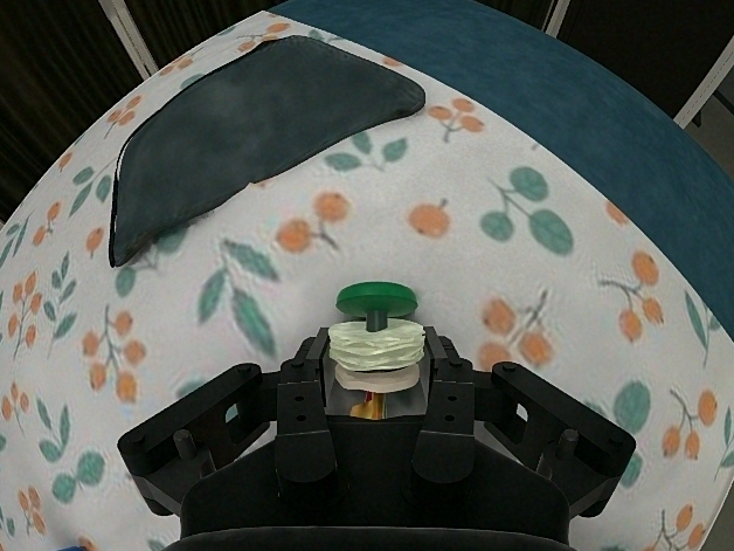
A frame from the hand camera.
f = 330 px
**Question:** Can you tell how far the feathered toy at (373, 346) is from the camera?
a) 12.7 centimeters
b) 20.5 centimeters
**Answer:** a) 12.7 centimeters

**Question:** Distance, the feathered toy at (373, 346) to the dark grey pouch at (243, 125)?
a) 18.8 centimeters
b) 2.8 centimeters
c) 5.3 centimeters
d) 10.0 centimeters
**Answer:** a) 18.8 centimeters

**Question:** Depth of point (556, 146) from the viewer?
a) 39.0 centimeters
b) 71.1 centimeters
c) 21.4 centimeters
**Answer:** c) 21.4 centimeters

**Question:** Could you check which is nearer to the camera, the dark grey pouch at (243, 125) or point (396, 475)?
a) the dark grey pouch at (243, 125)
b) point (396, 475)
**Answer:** b) point (396, 475)

